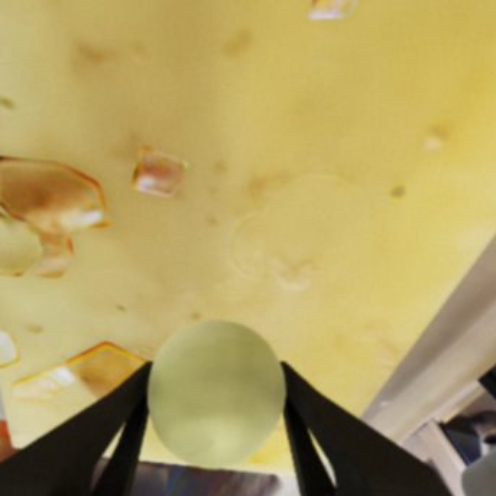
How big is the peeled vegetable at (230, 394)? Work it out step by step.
True size ≈ 5.9 cm
Edge pixels: (147, 394), (285, 394)
Size in the image = 285 − 147 = 138 px
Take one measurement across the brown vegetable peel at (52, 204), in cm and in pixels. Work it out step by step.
True size ≈ 4.5 cm
Edge pixels: (20, 220), (97, 182)
Size in the image = √((97 − 20)² + (220 − 182)²) = 86 px
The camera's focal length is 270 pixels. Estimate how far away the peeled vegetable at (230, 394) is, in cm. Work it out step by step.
Depth = focal length × true size / size in the image = 270 × 5.9 / 138 = 11.5 cm
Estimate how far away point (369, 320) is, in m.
0.175
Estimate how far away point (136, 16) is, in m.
0.104
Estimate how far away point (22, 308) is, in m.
0.168
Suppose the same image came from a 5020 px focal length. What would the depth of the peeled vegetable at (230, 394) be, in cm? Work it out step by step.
Depth = focal length × true size / size in the image = 5020 × 5.9 / 138 = 214.6 cm
